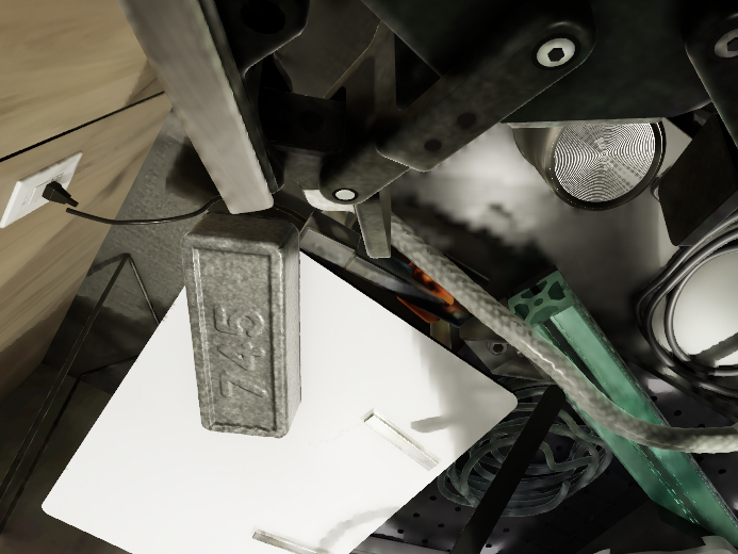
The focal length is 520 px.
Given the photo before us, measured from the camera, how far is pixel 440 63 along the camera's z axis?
81 mm

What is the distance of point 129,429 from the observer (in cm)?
36.1

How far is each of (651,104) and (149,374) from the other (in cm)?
32.1

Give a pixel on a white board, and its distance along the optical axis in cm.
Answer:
[357,391], 32.2 cm

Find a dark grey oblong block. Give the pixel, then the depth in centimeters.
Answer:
(231,265), 25.9 centimeters

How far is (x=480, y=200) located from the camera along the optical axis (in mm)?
312

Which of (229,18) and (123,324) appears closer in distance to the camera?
(229,18)

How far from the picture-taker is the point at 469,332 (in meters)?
0.34

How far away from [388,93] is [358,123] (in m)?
0.01

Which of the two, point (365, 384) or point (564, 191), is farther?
point (365, 384)

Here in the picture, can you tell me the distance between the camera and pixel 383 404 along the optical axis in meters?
0.32

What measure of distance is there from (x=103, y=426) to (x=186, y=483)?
0.07 m

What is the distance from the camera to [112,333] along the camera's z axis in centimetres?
152.6

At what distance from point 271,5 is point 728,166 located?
0.11 m

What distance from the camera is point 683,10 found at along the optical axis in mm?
68

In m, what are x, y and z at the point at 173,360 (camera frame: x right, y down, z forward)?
(-0.116, 0.049, 0.328)

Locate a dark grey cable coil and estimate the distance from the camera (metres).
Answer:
(684,269), 0.310 metres

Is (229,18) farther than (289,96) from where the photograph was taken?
No

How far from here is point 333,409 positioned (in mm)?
331

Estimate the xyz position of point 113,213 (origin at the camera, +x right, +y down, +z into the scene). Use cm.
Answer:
(-60.4, -15.4, 130.3)
